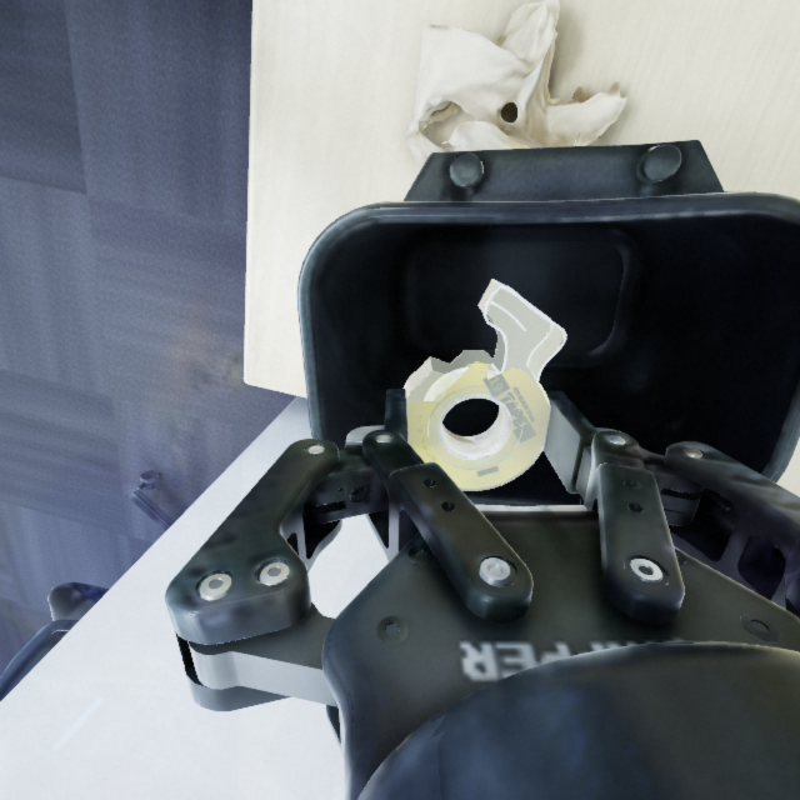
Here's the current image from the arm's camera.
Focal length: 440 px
gripper translation to the crumpled paper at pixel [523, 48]: Right 3.7 centimetres, up 14.6 centimetres, forward 12.4 centimetres.
